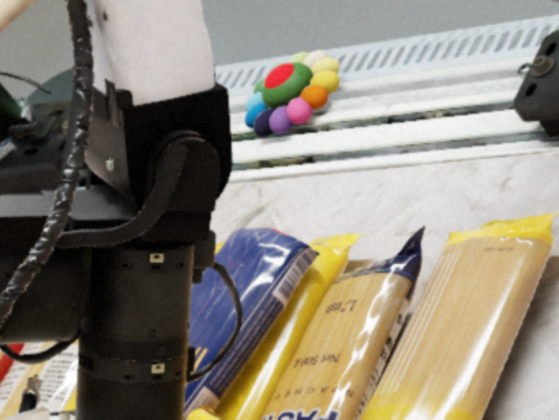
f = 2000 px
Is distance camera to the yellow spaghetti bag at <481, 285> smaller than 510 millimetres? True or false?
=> false
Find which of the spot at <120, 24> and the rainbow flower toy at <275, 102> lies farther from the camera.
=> rainbow flower toy at <275, 102>
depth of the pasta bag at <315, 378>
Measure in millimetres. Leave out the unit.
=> 1125
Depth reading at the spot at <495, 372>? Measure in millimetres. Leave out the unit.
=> 1068
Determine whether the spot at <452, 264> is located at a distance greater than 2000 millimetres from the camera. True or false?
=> false
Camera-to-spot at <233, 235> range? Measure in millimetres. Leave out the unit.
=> 1230
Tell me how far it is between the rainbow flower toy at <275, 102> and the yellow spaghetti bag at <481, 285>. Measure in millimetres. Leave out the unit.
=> 325
